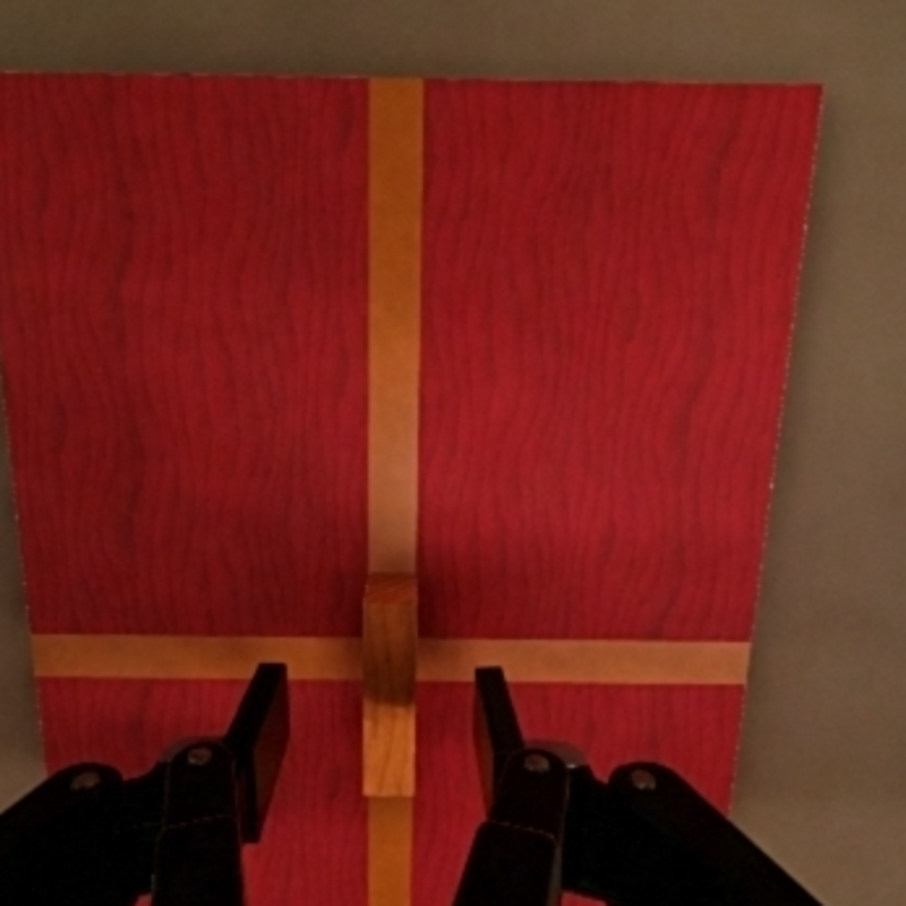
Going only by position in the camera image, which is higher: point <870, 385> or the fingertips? Point <870, 385> is higher in the camera image.
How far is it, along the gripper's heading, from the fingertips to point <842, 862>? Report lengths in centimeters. Estimated 4.7 centimeters.
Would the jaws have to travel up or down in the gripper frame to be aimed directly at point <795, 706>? It's down.
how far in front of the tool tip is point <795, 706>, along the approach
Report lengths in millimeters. 47 millimeters along the approach axis.
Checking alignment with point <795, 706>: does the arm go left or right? Pretty sure it's right.
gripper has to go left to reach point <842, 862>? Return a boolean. False
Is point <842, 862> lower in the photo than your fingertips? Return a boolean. True.
